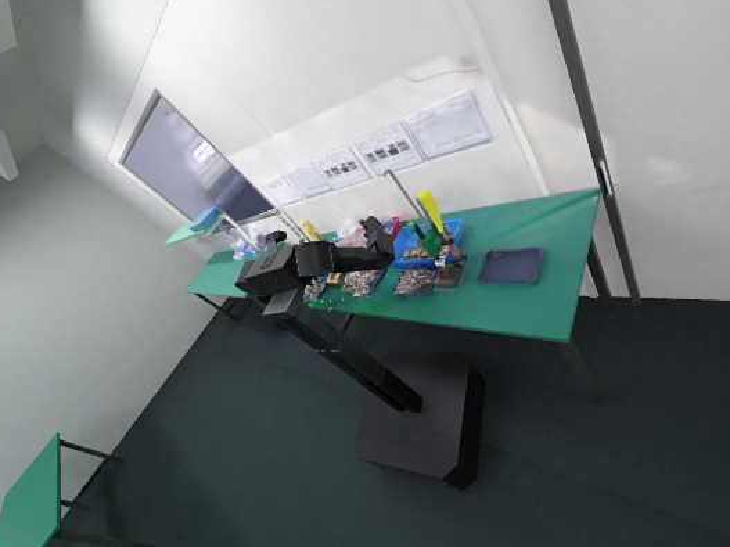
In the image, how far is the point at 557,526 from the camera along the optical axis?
4.185 feet

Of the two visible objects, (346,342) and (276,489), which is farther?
(276,489)

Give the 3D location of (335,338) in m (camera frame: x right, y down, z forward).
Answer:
(-0.117, 0.270, 1.324)

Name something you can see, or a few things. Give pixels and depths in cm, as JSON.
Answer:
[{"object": "dark blue tray", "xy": [502, 261], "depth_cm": 129.3}]

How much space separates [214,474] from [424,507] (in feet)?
6.463

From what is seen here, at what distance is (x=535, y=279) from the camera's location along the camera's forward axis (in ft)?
3.701

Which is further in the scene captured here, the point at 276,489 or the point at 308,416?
the point at 308,416

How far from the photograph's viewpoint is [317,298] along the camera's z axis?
6.445 feet

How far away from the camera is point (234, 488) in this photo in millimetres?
2466

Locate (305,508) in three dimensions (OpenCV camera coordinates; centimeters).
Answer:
(-36.3, 145.0, 199.4)

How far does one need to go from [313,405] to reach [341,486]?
677 mm

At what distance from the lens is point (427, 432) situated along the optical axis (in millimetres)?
1579

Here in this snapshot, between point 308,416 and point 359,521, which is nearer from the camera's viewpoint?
point 359,521

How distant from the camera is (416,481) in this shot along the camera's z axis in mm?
1705

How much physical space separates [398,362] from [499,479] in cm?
75.1

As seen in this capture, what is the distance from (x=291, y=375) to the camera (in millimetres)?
2917

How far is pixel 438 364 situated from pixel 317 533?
1183mm

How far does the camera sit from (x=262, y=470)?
94.92 inches
